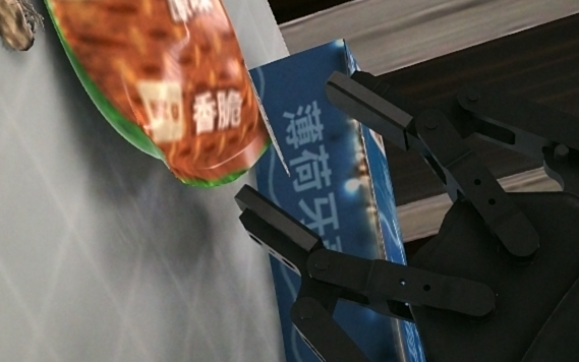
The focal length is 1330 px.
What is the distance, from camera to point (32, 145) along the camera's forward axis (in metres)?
0.377

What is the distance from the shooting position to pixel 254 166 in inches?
23.74

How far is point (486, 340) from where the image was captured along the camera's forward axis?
1.525 ft

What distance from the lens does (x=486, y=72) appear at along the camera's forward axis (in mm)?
965

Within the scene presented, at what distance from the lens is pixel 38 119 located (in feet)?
1.268

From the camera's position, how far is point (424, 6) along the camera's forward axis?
87.5 cm

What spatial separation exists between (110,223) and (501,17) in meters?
0.515

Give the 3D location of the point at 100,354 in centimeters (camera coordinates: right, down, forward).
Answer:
(-5.5, 5.0, 38.3)

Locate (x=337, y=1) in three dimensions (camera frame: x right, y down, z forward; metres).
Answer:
(0.032, -0.119, 0.883)

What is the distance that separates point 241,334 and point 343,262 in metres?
0.057

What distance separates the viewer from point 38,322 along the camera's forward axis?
0.350 m

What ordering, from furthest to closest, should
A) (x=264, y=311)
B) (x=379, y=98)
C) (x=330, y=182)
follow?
1. (x=330, y=182)
2. (x=264, y=311)
3. (x=379, y=98)

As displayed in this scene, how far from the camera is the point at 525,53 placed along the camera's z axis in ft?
3.099

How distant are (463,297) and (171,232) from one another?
10.5cm

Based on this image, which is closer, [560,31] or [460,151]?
[460,151]

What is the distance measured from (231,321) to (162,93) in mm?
126

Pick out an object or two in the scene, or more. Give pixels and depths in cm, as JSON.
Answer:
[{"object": "snack bag", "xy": [201, 123], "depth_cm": 43.0}]

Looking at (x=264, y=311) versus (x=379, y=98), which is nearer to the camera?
(x=379, y=98)
